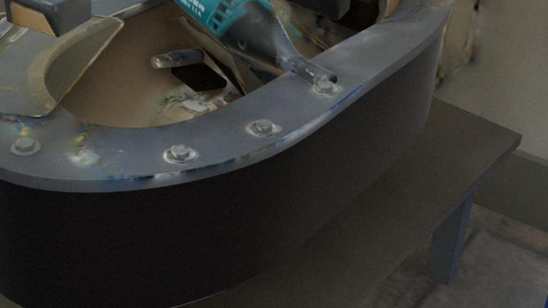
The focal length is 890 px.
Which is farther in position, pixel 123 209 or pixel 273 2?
pixel 273 2

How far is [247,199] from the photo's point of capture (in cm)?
56.1

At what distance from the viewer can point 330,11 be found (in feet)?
2.46

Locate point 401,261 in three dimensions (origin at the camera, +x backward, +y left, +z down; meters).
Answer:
(-0.787, -0.113, 0.095)

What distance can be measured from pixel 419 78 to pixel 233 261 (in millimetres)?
236

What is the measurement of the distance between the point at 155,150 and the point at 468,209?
57.5 centimetres

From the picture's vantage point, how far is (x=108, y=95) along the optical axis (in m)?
0.69

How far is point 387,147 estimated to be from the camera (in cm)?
70.4

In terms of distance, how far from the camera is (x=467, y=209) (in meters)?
1.02

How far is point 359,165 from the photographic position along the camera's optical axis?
670 mm

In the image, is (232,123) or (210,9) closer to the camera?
(232,123)

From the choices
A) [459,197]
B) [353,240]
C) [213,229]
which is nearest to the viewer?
[213,229]

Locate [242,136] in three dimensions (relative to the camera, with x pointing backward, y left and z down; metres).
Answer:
(-0.547, 0.020, -0.011)

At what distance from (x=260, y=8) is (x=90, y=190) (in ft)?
0.68

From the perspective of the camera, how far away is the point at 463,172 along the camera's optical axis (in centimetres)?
89.1

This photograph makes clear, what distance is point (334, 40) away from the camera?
81.6 centimetres

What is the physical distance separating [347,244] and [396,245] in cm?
4.3
